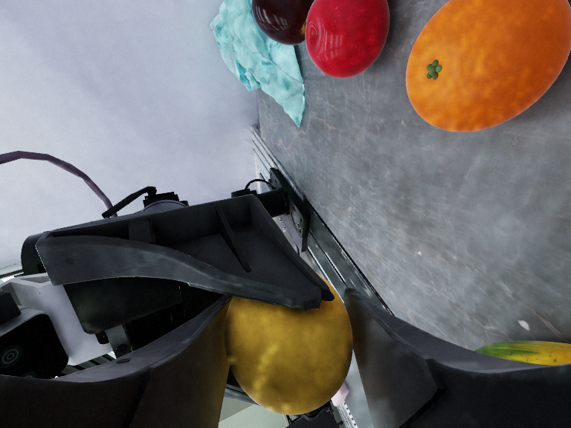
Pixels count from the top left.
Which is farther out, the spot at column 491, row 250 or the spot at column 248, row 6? The spot at column 248, row 6.
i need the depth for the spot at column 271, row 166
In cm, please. 71.1 centimeters.
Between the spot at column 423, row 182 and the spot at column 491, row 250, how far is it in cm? 8.1 centimeters.
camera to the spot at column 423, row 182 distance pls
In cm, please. 24.6 centimeters.
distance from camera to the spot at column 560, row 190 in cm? 15.4 centimeters.
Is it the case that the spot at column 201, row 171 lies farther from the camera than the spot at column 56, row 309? Yes.
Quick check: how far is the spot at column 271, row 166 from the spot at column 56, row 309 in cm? 61.0 centimeters.
